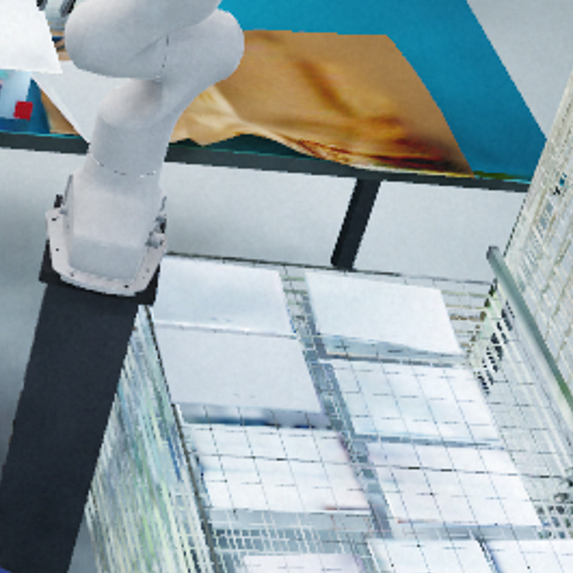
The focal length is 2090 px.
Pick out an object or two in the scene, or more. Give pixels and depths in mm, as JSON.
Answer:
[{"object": "white sheet", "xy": [262, 305], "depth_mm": 3373}, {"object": "brown wavy sheet", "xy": [340, 89], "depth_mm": 3673}]

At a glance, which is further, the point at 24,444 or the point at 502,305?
the point at 502,305

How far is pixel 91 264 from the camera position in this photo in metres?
3.000

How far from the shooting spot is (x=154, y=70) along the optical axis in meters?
2.905

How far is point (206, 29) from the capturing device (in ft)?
9.551

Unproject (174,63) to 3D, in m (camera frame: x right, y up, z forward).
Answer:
(-0.156, 0.309, 2.905)

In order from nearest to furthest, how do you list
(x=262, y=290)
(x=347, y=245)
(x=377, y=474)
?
(x=377, y=474)
(x=262, y=290)
(x=347, y=245)

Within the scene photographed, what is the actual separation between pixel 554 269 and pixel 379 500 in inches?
19.15

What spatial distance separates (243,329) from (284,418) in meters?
0.188

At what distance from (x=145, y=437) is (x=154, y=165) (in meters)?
0.477

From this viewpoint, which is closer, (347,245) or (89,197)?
(89,197)

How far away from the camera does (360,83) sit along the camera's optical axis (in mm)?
3710

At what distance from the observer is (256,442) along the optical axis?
3133 mm

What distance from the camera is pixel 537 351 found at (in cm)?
337.2

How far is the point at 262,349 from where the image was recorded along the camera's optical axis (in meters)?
3.278

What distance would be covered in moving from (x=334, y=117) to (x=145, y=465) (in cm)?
72.6

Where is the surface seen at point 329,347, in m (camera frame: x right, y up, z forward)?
(0.070, -0.098, 3.376)

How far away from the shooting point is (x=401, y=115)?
3.655 metres
